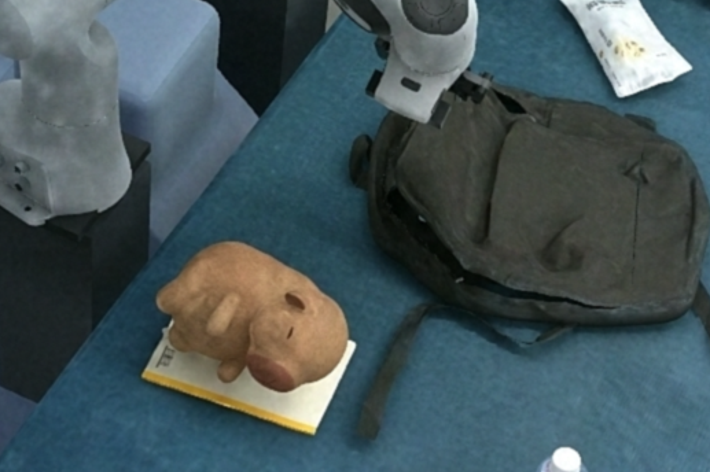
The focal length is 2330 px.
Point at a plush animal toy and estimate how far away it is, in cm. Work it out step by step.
Location: (297, 327)
Edges: (181, 271), (329, 374)
Apparent size = sqrt((329 - 181)^2 + (374 - 271)^2) = 180 px
True size: about 20.0 cm
Depth = focal length * true size / apparent size = 2330 * 20.0 / 180 = 258.9 cm
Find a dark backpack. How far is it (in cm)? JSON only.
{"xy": [488, 188], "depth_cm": 283.5}
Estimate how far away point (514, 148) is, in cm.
287.2
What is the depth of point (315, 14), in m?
3.24
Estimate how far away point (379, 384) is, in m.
2.66
